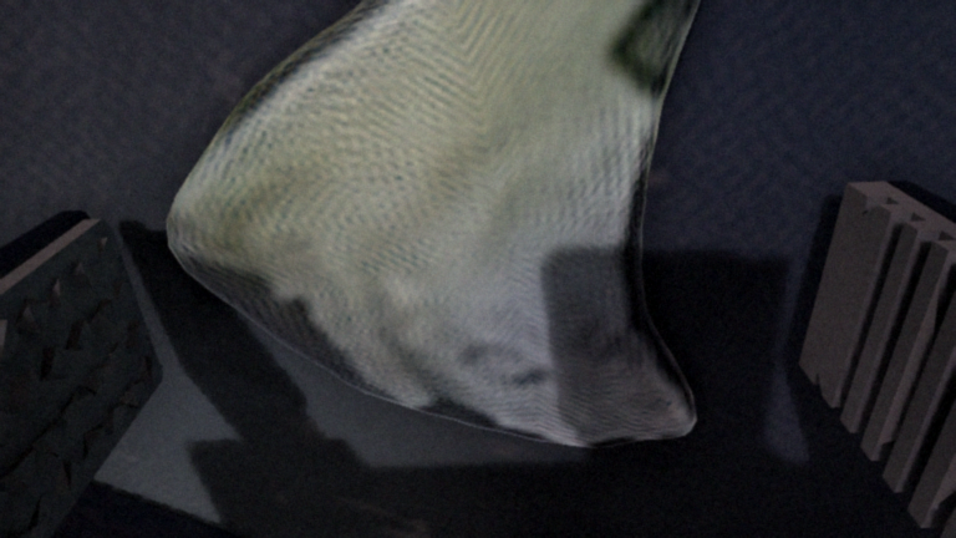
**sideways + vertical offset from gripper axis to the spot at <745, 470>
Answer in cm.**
In the gripper's own frame, pointing the fingers straight at the spot at <745, 470> calls for a shift of 4.4 centimetres to the right and 4.1 centimetres down.

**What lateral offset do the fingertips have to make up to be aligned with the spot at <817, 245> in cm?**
Just about 4.2 centimetres to the right.

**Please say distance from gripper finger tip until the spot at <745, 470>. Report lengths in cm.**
About 6.1 centimetres.

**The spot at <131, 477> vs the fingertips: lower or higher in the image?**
In the image, the spot at <131, 477> appears lower than the fingertips.

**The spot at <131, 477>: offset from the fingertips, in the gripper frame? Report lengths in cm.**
The fingertips will meet the spot at <131, 477> after a gripper-frame move of 5.9 centimetres to the left, 4.4 centimetres down and 1.2 centimetres forward.

